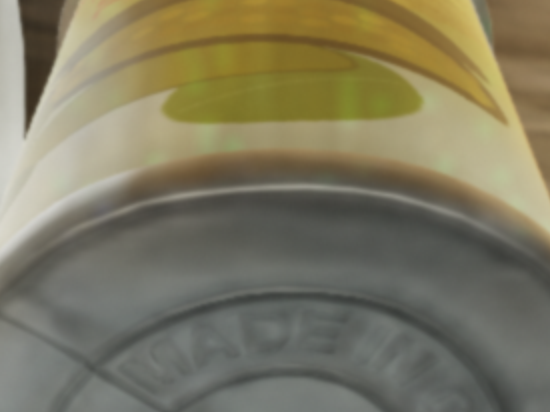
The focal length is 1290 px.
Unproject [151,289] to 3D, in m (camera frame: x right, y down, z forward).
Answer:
(-0.007, 0.005, 0.072)

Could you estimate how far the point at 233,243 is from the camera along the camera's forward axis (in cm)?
7.1

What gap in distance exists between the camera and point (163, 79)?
83mm

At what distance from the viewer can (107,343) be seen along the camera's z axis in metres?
0.074

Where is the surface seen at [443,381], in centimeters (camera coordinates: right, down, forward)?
(1.0, 1.0, 7.7)

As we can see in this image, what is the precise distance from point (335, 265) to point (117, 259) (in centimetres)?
1.2

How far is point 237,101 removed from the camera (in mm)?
78

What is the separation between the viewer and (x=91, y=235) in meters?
0.069

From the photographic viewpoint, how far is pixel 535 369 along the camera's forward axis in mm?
76

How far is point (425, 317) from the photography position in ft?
0.245

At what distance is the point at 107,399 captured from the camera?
0.076m

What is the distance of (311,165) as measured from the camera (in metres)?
0.069

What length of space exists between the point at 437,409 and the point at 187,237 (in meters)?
0.020

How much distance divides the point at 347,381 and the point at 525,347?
0.035ft

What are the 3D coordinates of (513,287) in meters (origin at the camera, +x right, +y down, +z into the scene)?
(0.013, 0.005, 0.073)
